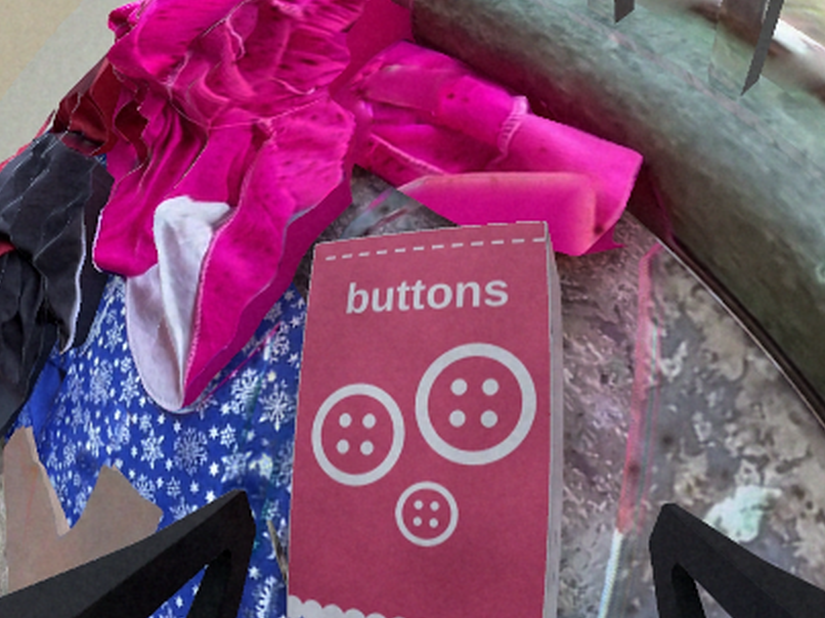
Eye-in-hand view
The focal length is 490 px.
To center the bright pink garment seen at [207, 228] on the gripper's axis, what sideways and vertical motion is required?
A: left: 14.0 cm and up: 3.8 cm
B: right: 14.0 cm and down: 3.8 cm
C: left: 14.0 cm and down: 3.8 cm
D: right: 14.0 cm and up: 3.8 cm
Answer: A
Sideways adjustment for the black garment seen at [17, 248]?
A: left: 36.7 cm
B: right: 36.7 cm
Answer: A
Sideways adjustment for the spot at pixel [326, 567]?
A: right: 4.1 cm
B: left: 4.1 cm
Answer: B
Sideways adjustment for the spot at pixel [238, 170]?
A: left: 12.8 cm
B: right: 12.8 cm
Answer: A
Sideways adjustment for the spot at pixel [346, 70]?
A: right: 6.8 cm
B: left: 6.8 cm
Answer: B
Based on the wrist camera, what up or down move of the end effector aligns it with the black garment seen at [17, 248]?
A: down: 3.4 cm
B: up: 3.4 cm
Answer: B
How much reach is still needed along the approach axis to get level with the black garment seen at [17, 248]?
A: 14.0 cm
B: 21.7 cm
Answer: B
